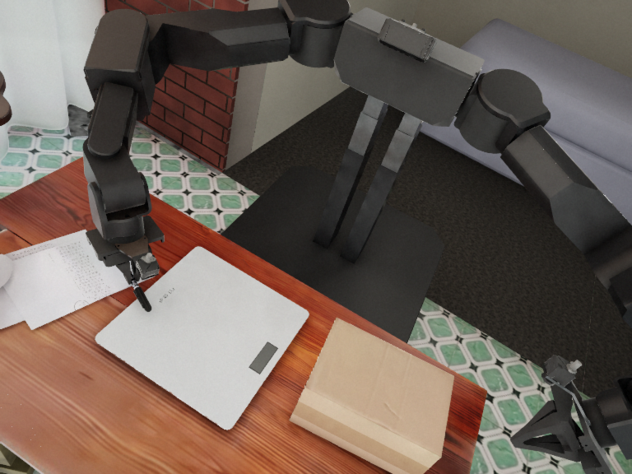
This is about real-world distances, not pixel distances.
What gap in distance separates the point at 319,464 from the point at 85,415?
35.3cm

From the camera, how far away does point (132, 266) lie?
76.7 centimetres

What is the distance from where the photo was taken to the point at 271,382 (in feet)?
2.500

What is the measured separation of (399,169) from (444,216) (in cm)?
98.9

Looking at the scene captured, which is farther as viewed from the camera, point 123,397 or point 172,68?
point 172,68

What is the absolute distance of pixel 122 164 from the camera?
658 mm

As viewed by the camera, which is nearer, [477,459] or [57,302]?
[57,302]

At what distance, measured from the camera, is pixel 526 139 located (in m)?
0.793

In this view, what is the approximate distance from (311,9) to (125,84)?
0.377 meters

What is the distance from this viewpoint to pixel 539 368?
1.580 m

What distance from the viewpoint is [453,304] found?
66.32 inches

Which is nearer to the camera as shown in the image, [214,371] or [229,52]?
[214,371]

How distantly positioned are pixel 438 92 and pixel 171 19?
0.505 metres

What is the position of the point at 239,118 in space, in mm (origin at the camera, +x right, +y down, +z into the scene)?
(-295, -461, 1757)

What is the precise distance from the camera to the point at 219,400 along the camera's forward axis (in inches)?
27.57

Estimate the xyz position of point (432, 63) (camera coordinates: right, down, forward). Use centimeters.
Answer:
(21.0, -31.2, 81.6)

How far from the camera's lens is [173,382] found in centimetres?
70.2
